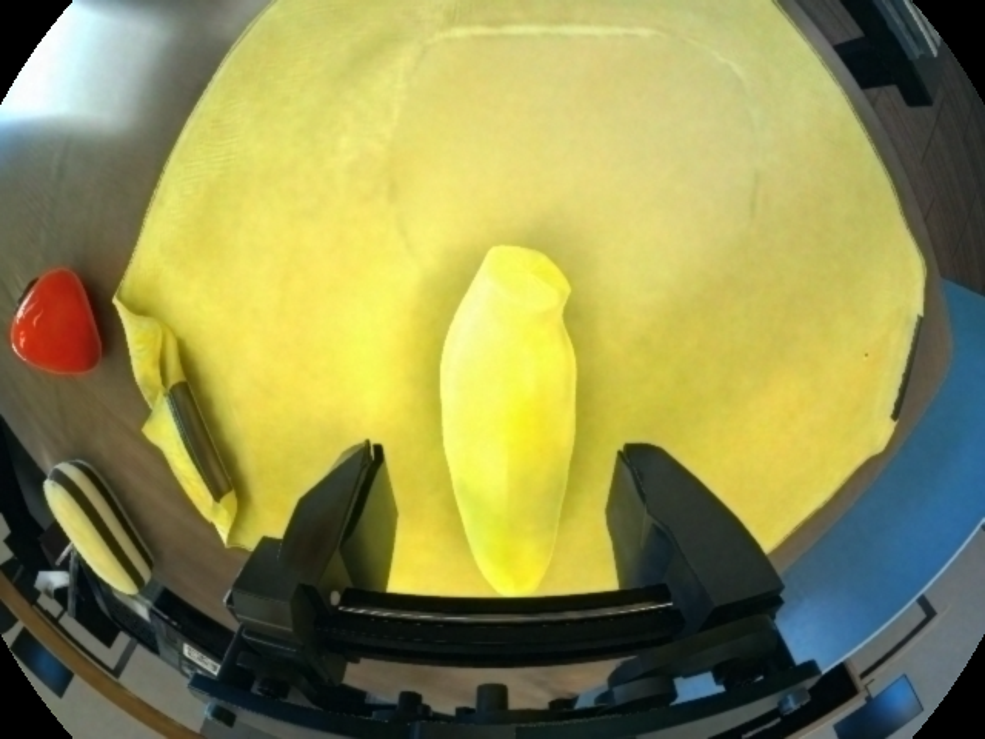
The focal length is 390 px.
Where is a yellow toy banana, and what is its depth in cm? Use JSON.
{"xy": [507, 337], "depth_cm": 7.0}
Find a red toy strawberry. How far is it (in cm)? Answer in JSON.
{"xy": [60, 350], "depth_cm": 7.7}
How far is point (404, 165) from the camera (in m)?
0.085
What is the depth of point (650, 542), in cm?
6.0
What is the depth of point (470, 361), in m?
0.073
